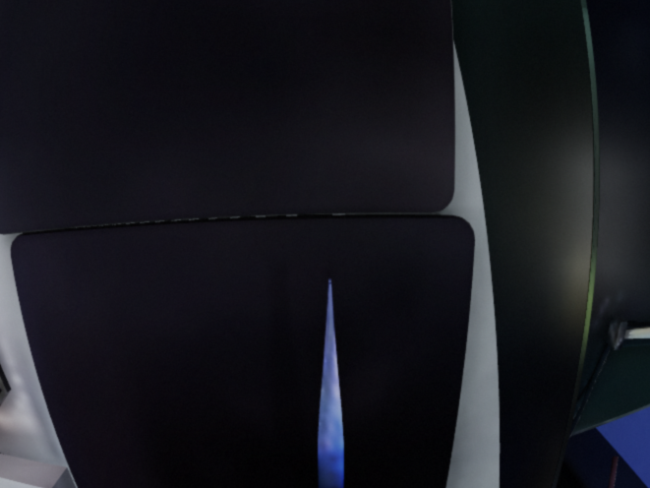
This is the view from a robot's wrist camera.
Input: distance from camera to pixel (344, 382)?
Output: 12.8 centimeters
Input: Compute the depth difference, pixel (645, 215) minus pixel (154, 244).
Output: 11.6 centimeters
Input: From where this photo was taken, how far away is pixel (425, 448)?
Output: 13.3 centimeters
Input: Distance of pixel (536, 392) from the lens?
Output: 13.7 centimeters
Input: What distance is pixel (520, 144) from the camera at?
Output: 12.1 centimeters
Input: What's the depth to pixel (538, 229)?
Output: 12.6 centimeters
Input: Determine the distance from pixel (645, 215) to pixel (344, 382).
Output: 24.8 centimeters
